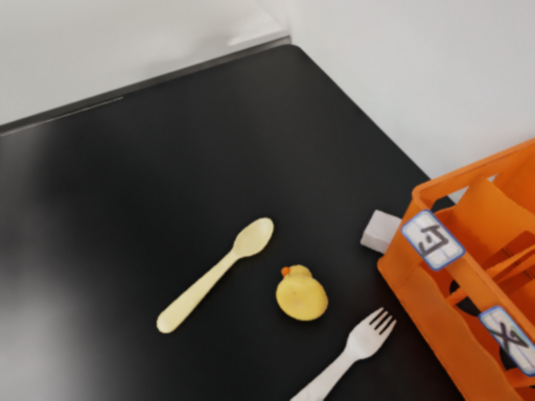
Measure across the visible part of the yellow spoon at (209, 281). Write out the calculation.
Real size ≈ 15.9 cm
Edges: (160, 331), (271, 220)
Size in pixels = √((271 − 160)² + (331 − 220)²) = 157 px
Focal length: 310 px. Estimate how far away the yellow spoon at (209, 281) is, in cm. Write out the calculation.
Distance from the camera = focal length × real size ÷ size in pixels = 310 × 15.9 ÷ 157 = 31.4 cm
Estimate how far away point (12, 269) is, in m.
0.35
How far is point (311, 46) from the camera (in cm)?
53.8
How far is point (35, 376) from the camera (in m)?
0.29
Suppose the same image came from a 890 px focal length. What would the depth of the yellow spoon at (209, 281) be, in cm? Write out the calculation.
Distance from the camera = focal length × real size ÷ size in pixels = 890 × 15.9 ÷ 157 = 90.1 cm
